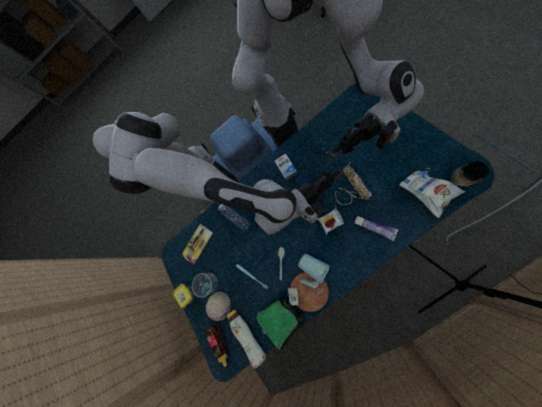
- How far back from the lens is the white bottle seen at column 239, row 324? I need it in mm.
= 854
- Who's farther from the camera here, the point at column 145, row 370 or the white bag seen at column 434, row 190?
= point at column 145, row 370
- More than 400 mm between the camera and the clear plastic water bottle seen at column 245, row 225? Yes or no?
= Yes
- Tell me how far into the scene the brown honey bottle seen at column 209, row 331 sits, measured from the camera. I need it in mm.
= 881
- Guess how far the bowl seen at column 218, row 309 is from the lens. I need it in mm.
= 898
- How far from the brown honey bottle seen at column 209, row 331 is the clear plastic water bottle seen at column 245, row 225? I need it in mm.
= 470
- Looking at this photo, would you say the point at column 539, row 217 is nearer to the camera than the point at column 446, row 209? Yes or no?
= No
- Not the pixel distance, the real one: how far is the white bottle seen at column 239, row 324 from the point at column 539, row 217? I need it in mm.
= 1842
